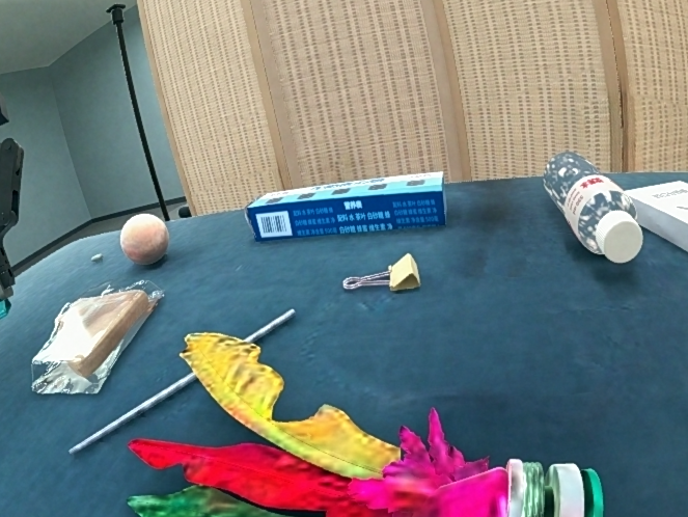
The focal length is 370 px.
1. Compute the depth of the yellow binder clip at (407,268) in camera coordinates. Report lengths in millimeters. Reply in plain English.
The yellow binder clip at (407,268) lies at roughly 265 mm from the camera.
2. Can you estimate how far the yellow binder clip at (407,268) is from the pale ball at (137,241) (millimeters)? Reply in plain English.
The yellow binder clip at (407,268) lies at a distance from the pale ball at (137,241) of about 313 mm.
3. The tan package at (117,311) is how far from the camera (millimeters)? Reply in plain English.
From the viewpoint of this photo, the tan package at (117,311) is 269 mm away.
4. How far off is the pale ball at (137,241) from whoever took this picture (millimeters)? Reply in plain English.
The pale ball at (137,241) sits 388 mm from the camera.
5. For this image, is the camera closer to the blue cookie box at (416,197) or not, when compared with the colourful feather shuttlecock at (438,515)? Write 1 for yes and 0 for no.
0
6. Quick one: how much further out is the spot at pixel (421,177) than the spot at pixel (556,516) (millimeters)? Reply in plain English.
The front-to-back separation from the spot at pixel (556,516) back to the spot at pixel (421,177) is 304 mm.
